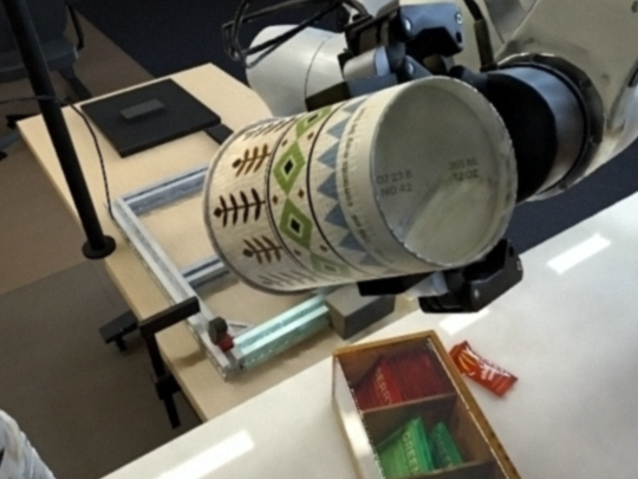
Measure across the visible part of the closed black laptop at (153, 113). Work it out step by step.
Real span ≈ 28.4 cm
Edges: (99, 132), (198, 99)
Span in the image = √((198 − 99)² + (132 − 99)²) = 104 px
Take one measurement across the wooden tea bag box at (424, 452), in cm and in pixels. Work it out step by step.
Real span ≈ 14.1 cm
Edges: (355, 474), (493, 431)
Span in the image = √((493 − 355)² + (474 − 431)²) = 145 px
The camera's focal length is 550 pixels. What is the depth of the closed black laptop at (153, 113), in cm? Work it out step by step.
Depth = focal length × real span ÷ span in the image = 550 × 28.4 ÷ 104 = 150.2 cm
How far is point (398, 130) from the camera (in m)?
0.174
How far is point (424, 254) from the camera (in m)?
0.178
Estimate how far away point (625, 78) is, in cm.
28.6
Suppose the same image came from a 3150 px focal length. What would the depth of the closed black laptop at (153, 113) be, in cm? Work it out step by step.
Depth = focal length × real span ÷ span in the image = 3150 × 28.4 ÷ 104 = 860.2 cm
